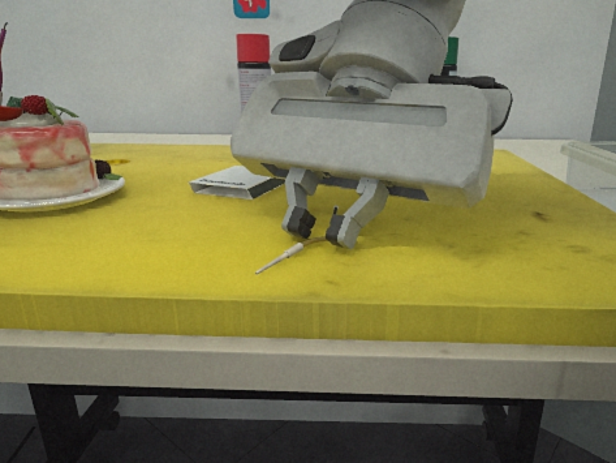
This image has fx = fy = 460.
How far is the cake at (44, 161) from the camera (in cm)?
39.6
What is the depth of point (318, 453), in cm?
115.2
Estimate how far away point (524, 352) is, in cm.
24.1
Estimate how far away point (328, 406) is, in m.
1.240
